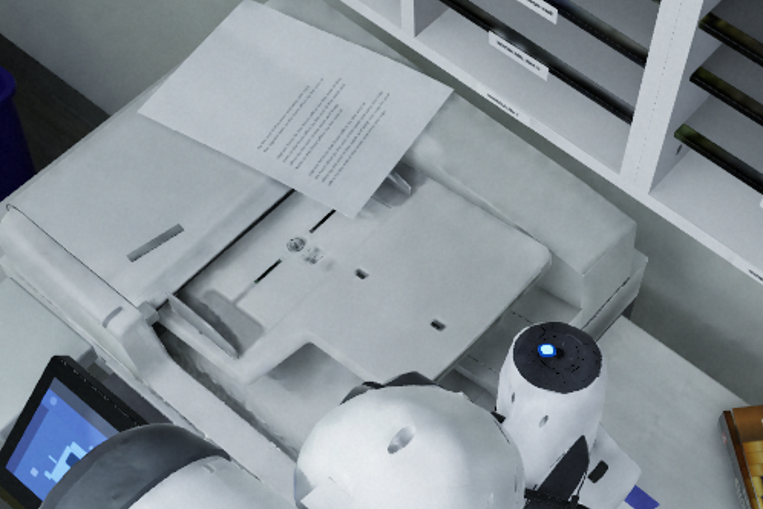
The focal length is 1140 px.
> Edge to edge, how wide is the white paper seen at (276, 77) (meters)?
Around 0.28 m.
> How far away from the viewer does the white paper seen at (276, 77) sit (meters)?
Around 1.31 m.
